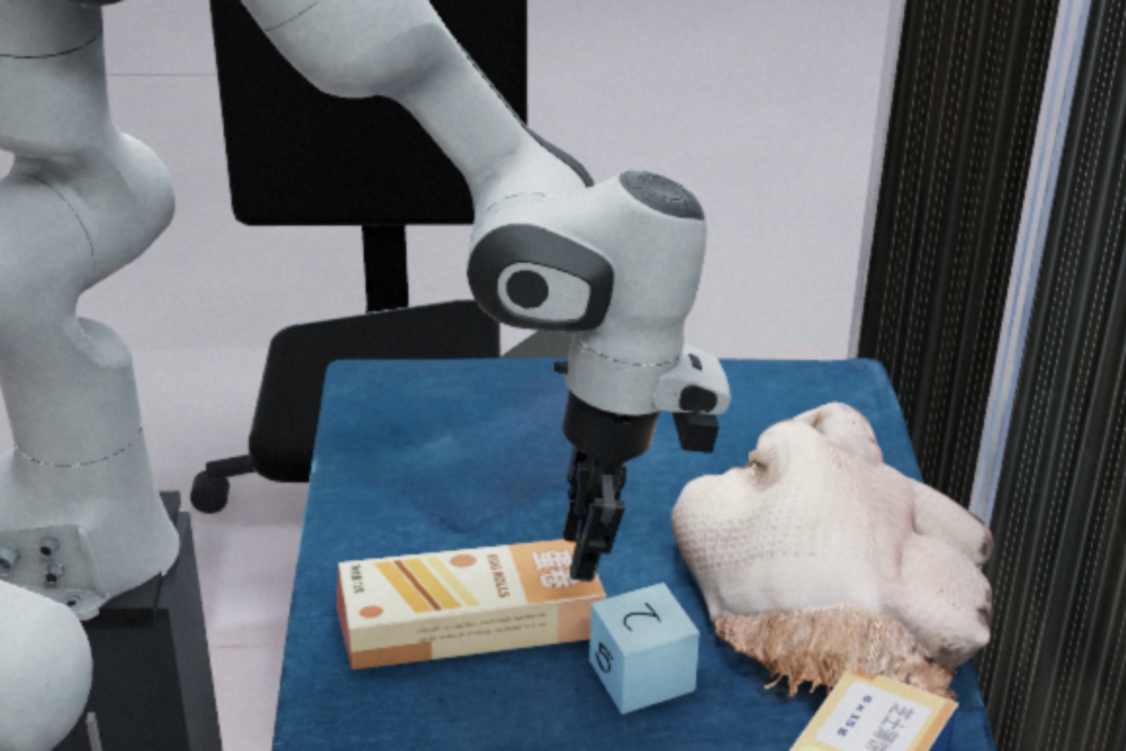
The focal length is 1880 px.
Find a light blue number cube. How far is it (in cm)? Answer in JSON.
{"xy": [631, 631], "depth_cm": 157.4}
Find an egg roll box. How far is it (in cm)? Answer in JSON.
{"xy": [510, 615], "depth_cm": 162.9}
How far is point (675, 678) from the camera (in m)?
1.595
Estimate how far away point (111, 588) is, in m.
1.674
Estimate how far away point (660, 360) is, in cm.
146.1
